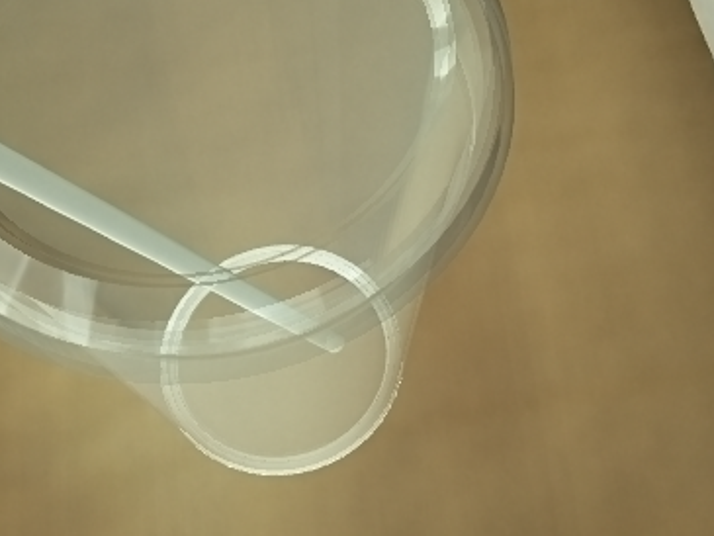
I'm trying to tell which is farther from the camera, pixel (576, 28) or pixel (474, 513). Pixel (576, 28)
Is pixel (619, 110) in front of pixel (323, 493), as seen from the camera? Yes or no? No
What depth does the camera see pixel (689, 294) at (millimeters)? 271 mm
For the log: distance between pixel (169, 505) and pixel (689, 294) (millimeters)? 143 mm
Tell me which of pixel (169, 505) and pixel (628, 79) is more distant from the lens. Pixel (628, 79)
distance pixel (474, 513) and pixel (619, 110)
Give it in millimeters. 124 mm
